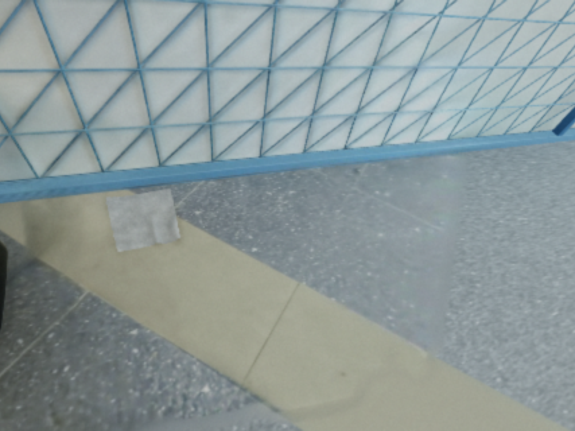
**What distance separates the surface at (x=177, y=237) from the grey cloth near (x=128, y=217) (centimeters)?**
11.1

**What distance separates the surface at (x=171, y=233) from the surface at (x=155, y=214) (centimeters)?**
6.1

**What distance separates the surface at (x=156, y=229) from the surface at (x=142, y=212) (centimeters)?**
5.7

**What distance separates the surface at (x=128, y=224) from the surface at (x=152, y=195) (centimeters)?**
8.2

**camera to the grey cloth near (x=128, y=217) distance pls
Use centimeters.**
66.9

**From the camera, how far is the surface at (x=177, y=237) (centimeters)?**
64.7

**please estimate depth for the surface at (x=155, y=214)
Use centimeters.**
68.2

